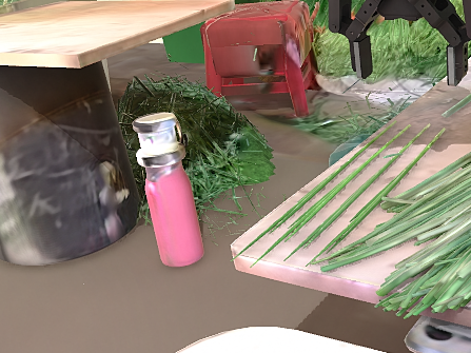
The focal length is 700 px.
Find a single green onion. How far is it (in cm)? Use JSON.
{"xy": [333, 175], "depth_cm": 69.4}
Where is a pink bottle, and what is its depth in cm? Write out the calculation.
Location: (179, 246)
Edges: (151, 219), (195, 210)
Apparent size = √((195 − 151)² + (219 − 210)²) = 45 px
Real size ≈ 7.3 cm
Distance = focal length × real size ÷ apparent size = 700 × 7.3 ÷ 45 = 113.6 cm
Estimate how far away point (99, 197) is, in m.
1.22
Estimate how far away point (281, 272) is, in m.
0.56
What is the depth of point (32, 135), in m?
1.12
